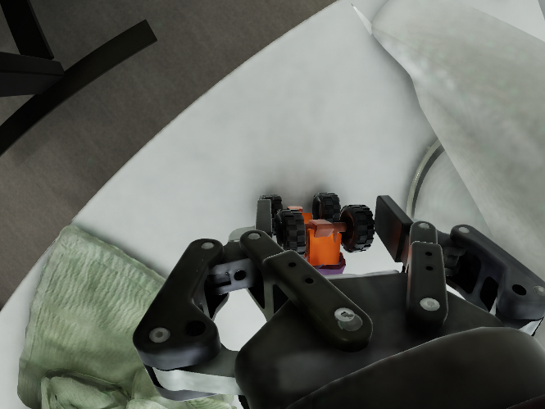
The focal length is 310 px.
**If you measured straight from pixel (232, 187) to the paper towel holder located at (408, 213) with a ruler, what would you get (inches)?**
roughly 5.8 in

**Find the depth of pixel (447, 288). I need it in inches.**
roughly 12.1 in

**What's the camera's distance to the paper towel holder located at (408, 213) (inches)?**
roughly 9.5 in

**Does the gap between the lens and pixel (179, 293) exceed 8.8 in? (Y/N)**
N

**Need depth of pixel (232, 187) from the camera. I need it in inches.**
roughly 8.0 in

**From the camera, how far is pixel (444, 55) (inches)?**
roughly 5.7 in

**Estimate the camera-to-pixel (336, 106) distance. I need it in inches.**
roughly 8.0 in

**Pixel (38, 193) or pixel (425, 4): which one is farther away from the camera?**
pixel (38, 193)

